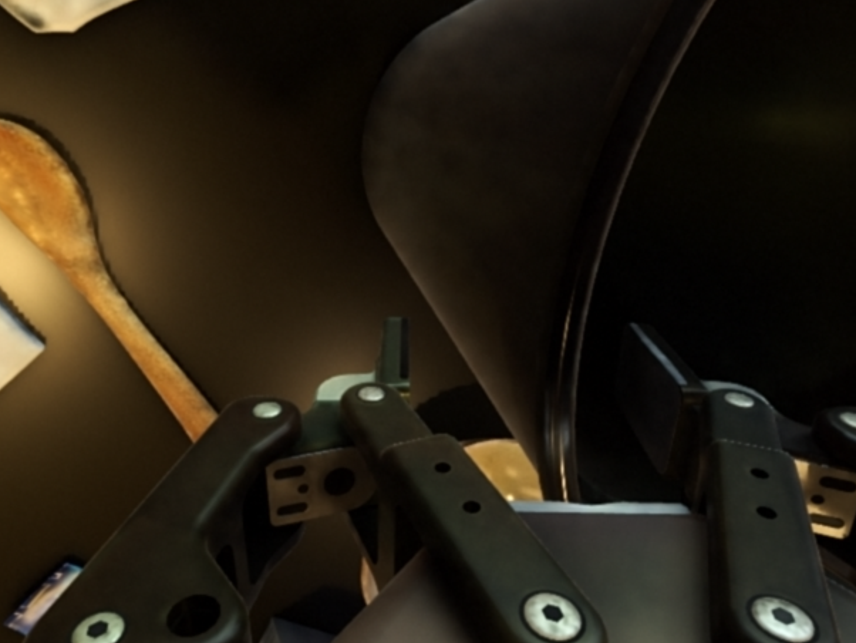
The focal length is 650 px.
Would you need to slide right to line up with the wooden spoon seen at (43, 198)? No.
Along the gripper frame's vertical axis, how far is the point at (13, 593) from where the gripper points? Down: 0.239 m.
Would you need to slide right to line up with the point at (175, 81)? No.
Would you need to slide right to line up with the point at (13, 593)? No.
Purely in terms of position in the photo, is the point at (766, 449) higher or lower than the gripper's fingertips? Lower.
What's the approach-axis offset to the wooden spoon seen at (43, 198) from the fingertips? About 0.164 m.
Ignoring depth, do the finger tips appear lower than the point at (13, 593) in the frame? No.
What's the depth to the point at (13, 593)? About 0.397 m.
